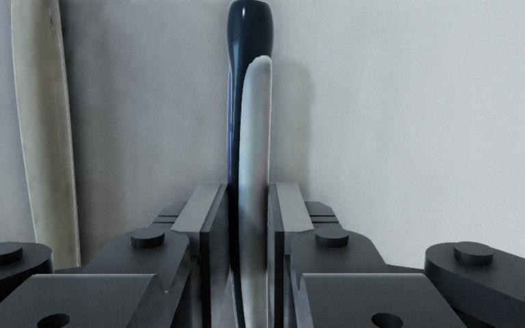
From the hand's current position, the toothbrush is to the left.
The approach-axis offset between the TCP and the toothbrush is 1.5 centimetres.
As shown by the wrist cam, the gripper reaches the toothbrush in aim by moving up.
